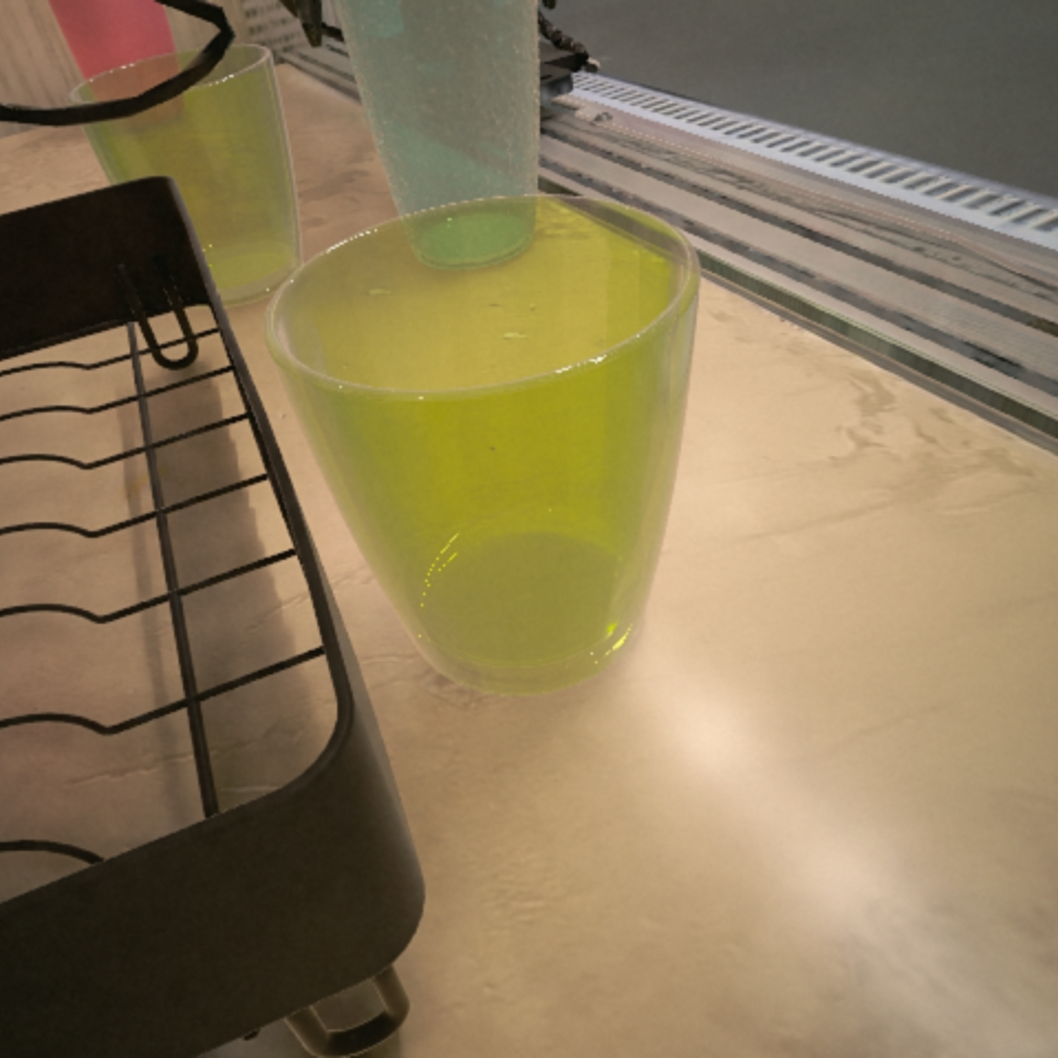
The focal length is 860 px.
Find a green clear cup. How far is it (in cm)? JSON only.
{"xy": [569, 378], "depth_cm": 13.5}
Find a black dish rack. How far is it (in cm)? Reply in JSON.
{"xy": [5, 977], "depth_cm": 10.1}
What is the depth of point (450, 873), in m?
0.173
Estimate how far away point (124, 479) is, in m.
0.297
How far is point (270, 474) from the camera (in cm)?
23.6
